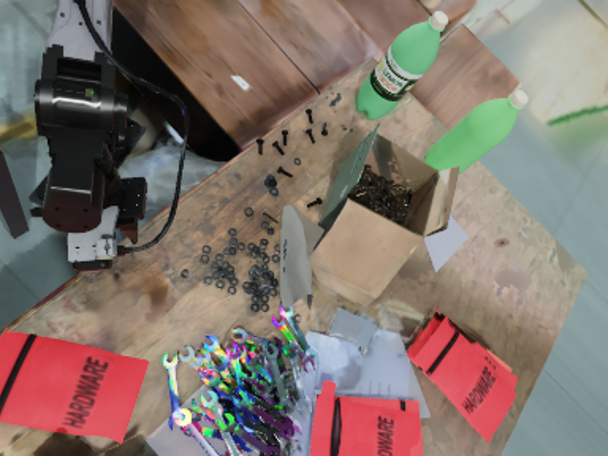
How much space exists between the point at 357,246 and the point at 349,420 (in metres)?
0.295

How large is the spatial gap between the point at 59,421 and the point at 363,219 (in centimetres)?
54.6

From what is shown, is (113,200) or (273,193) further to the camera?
(273,193)

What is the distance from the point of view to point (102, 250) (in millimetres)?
588

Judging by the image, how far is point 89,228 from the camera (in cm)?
55.2

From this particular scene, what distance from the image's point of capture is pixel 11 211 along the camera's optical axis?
4.352 feet

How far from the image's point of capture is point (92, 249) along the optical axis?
61.1 cm

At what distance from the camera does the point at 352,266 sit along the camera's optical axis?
35.29 inches

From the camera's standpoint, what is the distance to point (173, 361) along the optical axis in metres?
0.765

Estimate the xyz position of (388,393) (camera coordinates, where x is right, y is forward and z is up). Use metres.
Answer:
(0.153, 0.872, -0.298)

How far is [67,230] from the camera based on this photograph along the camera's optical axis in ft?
1.797

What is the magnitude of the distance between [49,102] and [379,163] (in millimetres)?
628

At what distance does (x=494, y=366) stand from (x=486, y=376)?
0.046 metres

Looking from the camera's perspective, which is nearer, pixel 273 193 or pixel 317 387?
pixel 317 387

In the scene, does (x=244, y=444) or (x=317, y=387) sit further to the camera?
(x=317, y=387)

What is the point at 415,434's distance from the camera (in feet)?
2.750

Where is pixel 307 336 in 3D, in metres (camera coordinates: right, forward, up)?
(0.008, 0.860, -0.191)
